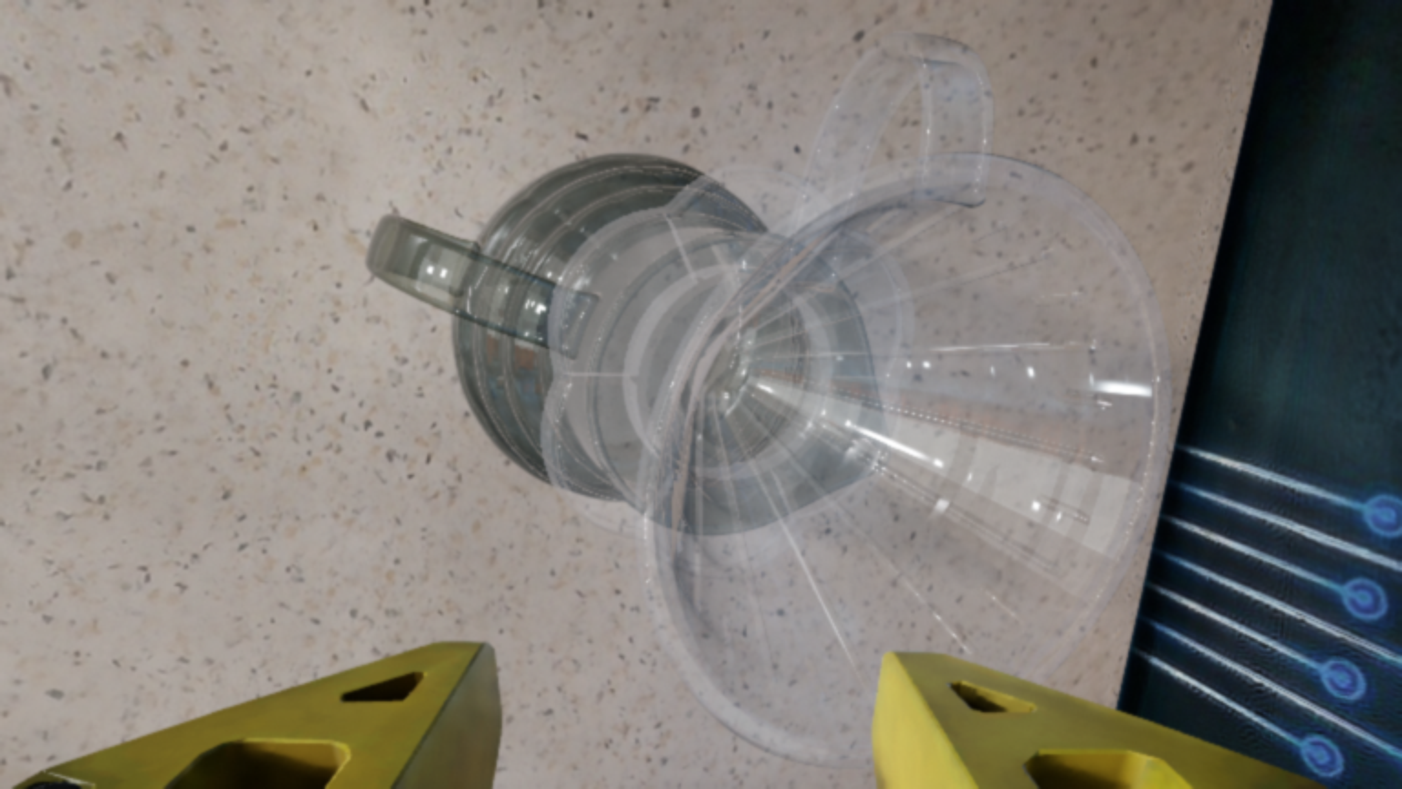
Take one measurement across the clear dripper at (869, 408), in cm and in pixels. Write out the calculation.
True span ~ 12.3 cm
Edge pixels: (709, 171), (1050, 675)
Apparent span = sqrt((1050 - 709)**2 + (675 - 171)**2) = 609 px
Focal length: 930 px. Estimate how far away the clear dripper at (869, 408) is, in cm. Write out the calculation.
Distance from the camera = focal length * true span / apparent span = 930 * 12.3 / 609 = 18.8 cm
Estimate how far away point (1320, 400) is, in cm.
39.7
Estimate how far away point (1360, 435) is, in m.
0.383
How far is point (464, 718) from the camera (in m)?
0.081
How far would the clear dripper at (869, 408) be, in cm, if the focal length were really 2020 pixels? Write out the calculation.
Distance from the camera = focal length * true span / apparent span = 2020 * 12.3 / 609 = 40.8 cm
